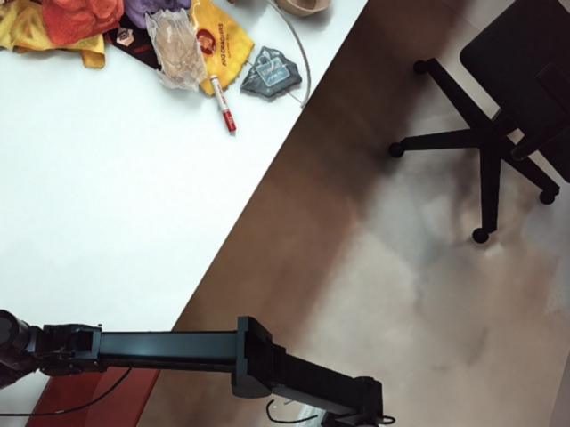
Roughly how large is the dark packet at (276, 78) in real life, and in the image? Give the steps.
Physical span ~ 8.6 cm
Edge pixels: (252, 66), (290, 86)
Span in pixels = sqrt((290 - 252)**2 + (86 - 66)**2) = 43 px
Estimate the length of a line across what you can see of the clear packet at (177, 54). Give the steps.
Physical span ~ 14.8 cm
Edge pixels: (168, 9), (185, 88)
Span in pixels = sqrt((185 - 168)**2 + (88 - 9)**2) = 81 px
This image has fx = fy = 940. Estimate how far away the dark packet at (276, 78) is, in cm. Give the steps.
Depth = focal length * physical span / span in pixels = 940 * 8.6 / 43 = 188.0 cm
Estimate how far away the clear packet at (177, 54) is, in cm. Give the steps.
Depth = focal length * physical span / span in pixels = 940 * 14.8 / 81 = 171.8 cm
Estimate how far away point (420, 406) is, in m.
2.647
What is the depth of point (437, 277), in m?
2.865
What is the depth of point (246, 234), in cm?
259.8
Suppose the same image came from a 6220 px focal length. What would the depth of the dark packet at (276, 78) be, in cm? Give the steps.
Depth = focal length * physical span / span in pixels = 6220 * 8.6 / 43 = 1244.0 cm
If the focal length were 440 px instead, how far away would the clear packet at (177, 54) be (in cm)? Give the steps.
Depth = focal length * physical span / span in pixels = 440 * 14.8 / 81 = 80.4 cm
